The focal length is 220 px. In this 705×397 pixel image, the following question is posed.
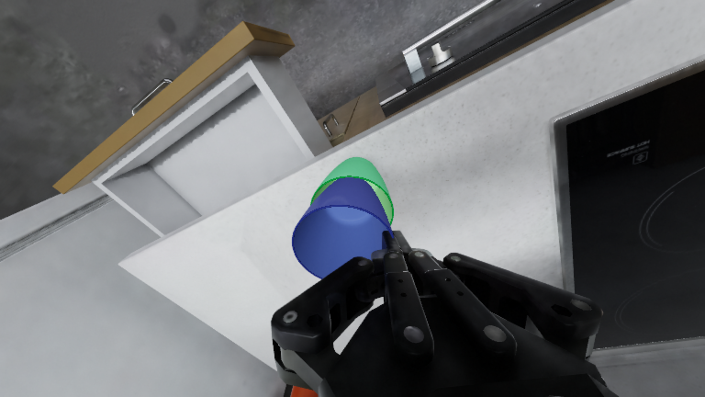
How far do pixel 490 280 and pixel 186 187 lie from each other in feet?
1.964

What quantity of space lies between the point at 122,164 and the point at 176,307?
353 millimetres

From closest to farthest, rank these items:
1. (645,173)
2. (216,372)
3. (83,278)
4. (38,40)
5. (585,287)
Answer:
1. (645,173)
2. (585,287)
3. (83,278)
4. (216,372)
5. (38,40)

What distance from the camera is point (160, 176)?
19.23 inches

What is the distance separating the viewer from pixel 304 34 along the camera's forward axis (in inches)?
35.85

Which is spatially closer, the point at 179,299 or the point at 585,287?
the point at 585,287

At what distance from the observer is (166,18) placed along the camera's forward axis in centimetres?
92.2

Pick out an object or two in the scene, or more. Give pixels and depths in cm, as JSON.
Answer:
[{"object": "oven knob", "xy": [439, 59], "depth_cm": 35.0}]

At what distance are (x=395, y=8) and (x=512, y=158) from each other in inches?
36.05

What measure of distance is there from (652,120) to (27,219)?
87.9 cm

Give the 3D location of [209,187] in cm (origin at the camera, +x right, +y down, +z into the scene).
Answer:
(-32.4, -2.4, 49.5)

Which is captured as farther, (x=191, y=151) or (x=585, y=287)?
(x=191, y=151)

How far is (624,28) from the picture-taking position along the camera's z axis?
0.583ft

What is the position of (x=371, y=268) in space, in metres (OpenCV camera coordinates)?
(0.010, 0.037, 0.115)

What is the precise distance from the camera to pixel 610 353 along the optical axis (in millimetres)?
427

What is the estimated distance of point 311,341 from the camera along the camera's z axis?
74 mm

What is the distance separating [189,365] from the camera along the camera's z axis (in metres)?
0.499

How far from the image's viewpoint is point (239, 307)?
451 millimetres
